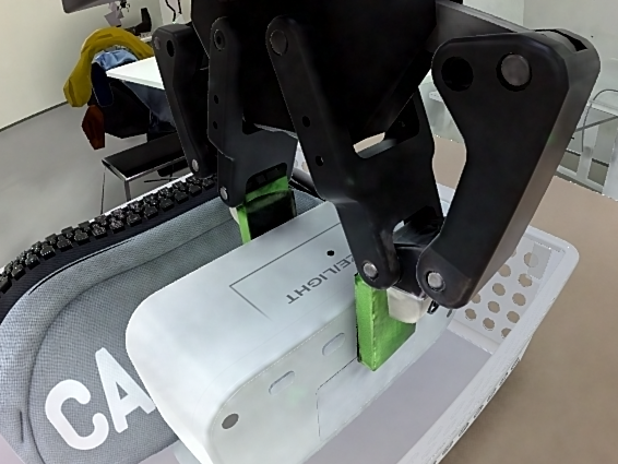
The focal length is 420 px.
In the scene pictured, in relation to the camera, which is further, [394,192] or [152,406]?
[152,406]

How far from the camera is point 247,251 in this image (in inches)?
5.48

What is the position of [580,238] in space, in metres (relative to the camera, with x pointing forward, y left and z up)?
(0.289, -0.218, -0.003)

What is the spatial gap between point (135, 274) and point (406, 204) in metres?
0.128

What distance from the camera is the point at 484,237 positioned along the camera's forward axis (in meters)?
0.071

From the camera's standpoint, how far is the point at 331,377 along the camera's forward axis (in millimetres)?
128

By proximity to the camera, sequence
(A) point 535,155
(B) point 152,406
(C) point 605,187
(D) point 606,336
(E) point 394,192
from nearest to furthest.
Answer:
(A) point 535,155
(E) point 394,192
(B) point 152,406
(D) point 606,336
(C) point 605,187

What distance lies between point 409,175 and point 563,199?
32.2 cm

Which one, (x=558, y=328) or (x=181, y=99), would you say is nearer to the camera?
(x=181, y=99)

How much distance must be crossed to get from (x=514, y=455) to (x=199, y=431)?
0.481 feet

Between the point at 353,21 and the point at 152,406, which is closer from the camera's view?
the point at 353,21

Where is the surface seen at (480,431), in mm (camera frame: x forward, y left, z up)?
(172, -81, -94)

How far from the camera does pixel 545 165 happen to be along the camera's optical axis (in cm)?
6.5

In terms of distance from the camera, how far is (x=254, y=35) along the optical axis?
0.097 m

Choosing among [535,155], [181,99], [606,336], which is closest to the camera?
[535,155]

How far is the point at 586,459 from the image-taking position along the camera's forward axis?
0.146 meters

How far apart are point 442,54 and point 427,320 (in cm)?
12.9

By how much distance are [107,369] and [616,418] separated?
9.82 inches

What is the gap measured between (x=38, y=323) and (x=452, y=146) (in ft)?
1.420

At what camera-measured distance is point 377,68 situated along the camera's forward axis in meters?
0.076

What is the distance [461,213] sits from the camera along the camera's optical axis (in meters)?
0.073

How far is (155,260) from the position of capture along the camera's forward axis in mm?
179

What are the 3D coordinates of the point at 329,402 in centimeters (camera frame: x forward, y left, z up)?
(13.4, -0.7, -5.8)
